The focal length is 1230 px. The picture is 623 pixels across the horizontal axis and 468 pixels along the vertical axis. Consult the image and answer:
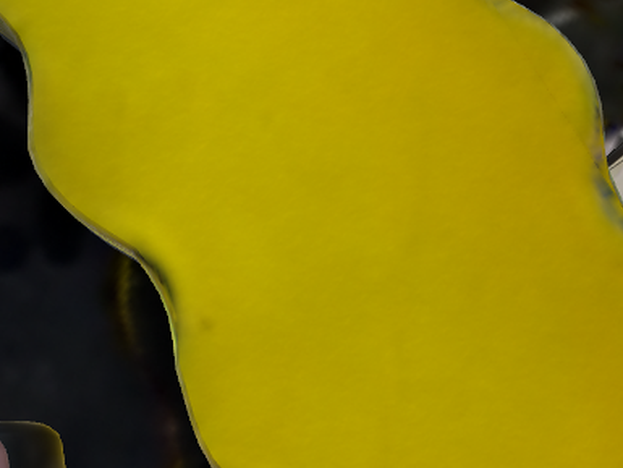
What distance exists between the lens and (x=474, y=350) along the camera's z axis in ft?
0.530

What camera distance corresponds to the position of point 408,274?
0.163 metres

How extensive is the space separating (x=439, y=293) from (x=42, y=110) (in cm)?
5.9

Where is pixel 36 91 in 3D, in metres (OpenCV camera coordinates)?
(-0.037, -0.019, 0.166)

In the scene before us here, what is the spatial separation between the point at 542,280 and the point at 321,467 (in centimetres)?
3.8

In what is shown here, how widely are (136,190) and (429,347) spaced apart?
4.4 centimetres

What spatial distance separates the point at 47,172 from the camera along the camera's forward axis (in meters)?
0.164

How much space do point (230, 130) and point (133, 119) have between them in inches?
0.52

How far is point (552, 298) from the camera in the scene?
163 mm

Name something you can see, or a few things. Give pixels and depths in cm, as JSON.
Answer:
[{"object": "yellow sponge", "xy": [429, 232], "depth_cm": 16.4}]

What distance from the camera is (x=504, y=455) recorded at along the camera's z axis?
159 mm

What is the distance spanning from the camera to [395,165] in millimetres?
166

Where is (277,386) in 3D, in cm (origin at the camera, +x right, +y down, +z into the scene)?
(-0.4, 2.0, 16.0)

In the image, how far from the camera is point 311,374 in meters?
0.161

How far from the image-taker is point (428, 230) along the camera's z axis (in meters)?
0.164
